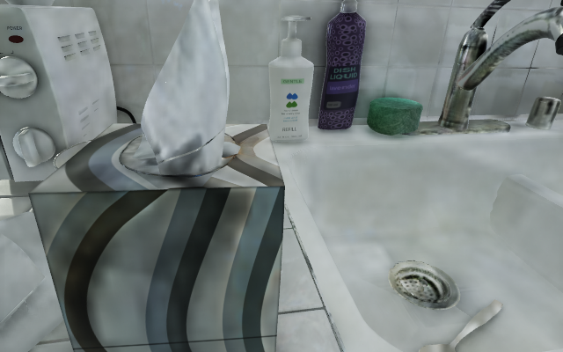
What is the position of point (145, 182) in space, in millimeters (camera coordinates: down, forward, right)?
(3, 163, -64)

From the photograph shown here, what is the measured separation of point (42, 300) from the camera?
0.266 metres

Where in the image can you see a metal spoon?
(486, 312)

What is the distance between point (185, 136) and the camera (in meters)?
0.163

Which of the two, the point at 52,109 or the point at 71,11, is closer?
the point at 52,109

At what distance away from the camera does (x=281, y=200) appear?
0.168 m

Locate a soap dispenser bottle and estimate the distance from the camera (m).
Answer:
[295,125], 0.599 m

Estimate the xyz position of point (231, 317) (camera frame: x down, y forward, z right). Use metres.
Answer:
(0.079, 0.194, -0.028)

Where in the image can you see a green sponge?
(396,114)

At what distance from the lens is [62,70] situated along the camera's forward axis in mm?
393

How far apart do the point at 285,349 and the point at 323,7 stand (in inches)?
22.60

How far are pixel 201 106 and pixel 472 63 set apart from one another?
0.604 m

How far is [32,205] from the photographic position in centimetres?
15.2

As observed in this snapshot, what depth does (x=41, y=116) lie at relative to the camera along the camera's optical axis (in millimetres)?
373

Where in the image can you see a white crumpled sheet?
(171, 113)

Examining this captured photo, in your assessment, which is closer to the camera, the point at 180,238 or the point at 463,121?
the point at 180,238

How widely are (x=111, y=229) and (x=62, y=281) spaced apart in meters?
0.040

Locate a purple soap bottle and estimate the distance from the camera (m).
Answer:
[342,71], 0.636 m

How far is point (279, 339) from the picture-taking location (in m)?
0.243

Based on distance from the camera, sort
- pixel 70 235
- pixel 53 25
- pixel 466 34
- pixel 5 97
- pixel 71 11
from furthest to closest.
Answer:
pixel 466 34, pixel 71 11, pixel 53 25, pixel 5 97, pixel 70 235

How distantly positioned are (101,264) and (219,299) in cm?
6.2

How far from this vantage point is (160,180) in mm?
165
